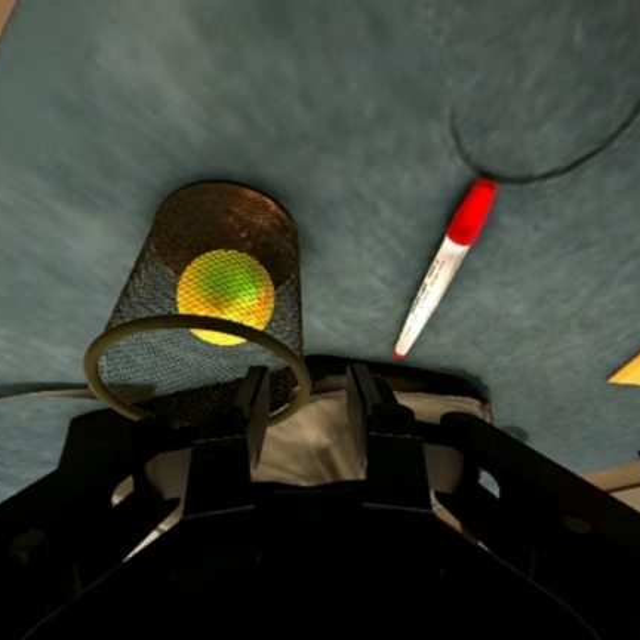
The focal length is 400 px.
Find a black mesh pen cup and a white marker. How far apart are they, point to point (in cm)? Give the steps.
Black mesh pen cup: at (264, 237), depth ≈ 21.8 cm
White marker: at (430, 288), depth ≈ 24.0 cm
Offset in the image plane ≈ 10.0 cm
Depth offset = 24.0 − 21.8 = 2.2 cm
Distance = √(offset in the image plane² + depth offset²) = √(10.0² + 2.2²) = 10.2 cm
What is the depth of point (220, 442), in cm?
9.0
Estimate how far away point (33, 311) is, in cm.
26.3
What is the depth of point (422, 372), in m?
0.33
